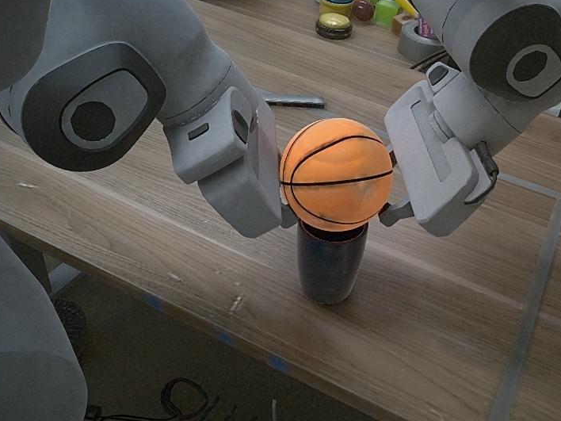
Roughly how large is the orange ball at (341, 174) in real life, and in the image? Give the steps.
Actual size ~ 11.6 cm
Opposite edges: (279, 174), (393, 174)
Size in the image = 393 - 279 = 114 px
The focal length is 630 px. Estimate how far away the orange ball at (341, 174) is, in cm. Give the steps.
Distance = focal length * actual size / size in the image = 630 * 11.6 / 114 = 64.1 cm
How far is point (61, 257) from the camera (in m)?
0.78
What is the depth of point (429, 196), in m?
0.61
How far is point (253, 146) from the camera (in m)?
0.62
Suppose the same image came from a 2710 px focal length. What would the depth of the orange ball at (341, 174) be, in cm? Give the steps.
Distance = focal length * actual size / size in the image = 2710 * 11.6 / 114 = 275.8 cm
